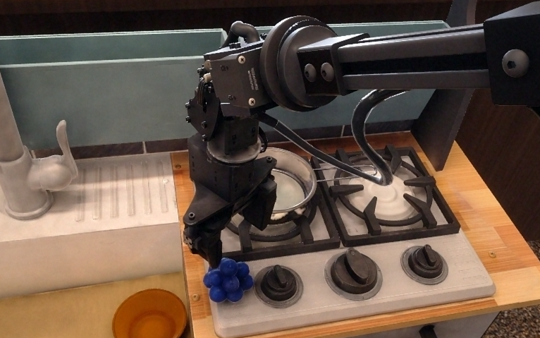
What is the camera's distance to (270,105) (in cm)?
28.3

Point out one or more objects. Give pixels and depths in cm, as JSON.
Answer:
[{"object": "orange bowl", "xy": [138, 316], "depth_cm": 58.4}, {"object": "tap lever", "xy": [56, 180], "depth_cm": 53.9}, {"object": "stove knob", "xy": [351, 270], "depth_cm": 50.5}]

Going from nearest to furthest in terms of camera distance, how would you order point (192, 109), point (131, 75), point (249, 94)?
point (249, 94), point (192, 109), point (131, 75)

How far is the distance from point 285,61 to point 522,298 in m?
0.42

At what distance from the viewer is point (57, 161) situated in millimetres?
542

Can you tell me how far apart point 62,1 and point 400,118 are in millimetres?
435

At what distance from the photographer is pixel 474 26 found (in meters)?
0.20

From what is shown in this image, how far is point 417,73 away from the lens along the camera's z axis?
0.21 m

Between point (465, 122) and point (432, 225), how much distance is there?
0.45 meters

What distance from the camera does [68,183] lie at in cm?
55.1

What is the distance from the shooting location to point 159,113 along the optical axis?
563 millimetres

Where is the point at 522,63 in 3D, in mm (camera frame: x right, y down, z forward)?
(78, -33, 162)

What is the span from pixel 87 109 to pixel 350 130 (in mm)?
335

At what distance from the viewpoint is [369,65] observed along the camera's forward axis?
0.776ft

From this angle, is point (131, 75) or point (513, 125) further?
point (513, 125)

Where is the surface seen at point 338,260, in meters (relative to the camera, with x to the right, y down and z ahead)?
(0.070, 0.092, 0.523)

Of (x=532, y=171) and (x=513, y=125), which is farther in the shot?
(x=532, y=171)

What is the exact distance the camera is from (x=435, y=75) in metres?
0.20
